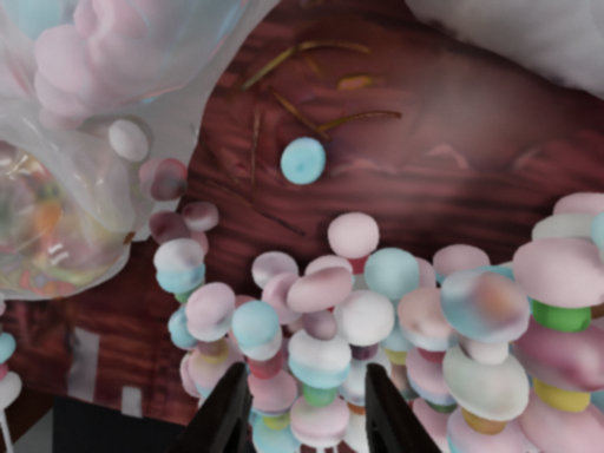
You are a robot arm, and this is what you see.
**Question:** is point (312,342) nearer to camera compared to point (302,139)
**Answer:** Yes

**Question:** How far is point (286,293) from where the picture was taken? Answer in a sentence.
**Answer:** The distance from the camera to point (286,293) is 5.8 in.

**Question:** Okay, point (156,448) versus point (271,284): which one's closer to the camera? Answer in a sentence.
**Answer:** In the comparison between point (156,448) and point (271,284), the closer to the camera is point (271,284).

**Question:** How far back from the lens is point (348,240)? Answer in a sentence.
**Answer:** The camera's distance to point (348,240) comes out to 6.3 in.

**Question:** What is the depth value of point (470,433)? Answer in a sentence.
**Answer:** The distance between the lens and point (470,433) is 4.9 in.

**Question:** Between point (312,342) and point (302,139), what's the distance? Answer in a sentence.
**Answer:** The distance of point (312,342) from point (302,139) is about 4.3 in.

